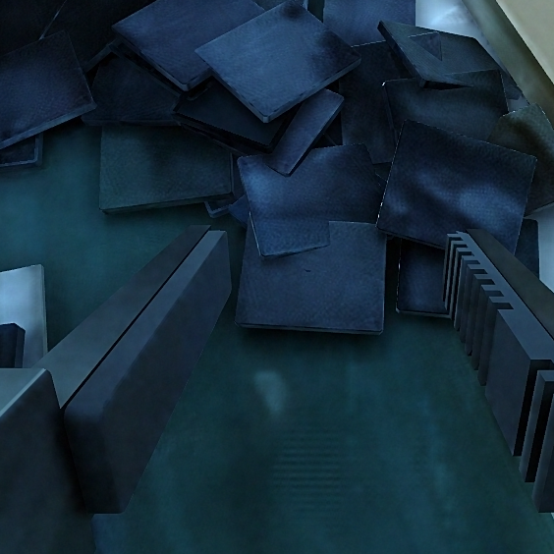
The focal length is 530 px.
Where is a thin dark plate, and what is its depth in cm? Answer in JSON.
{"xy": [349, 296], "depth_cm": 11.2}
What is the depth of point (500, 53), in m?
0.14
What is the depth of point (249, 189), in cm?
11.6
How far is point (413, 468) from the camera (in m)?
0.10
